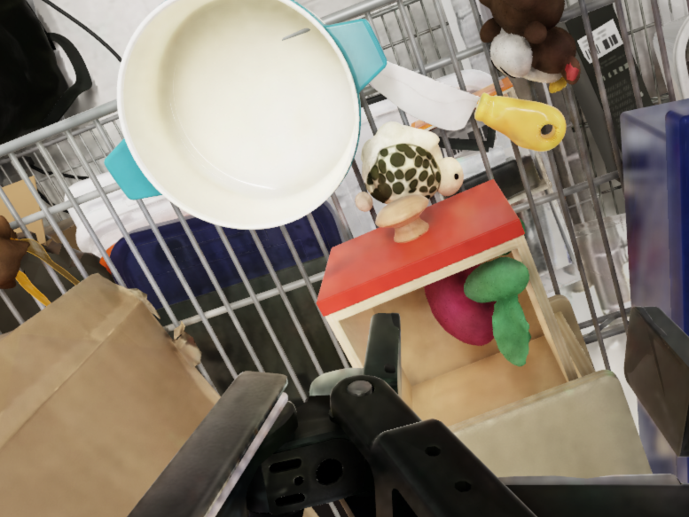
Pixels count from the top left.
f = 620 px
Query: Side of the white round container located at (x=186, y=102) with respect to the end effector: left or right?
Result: left
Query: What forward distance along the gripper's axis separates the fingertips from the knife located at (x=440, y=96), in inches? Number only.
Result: 9.1
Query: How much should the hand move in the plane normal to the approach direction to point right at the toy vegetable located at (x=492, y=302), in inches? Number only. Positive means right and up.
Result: [0.9, -2.5]
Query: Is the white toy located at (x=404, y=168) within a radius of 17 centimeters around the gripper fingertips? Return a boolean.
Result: false
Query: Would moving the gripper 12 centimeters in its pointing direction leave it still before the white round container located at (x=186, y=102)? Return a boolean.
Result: true
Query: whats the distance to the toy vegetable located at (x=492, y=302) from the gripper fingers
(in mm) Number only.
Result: 189
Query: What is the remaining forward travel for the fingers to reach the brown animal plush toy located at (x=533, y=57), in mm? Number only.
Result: 211
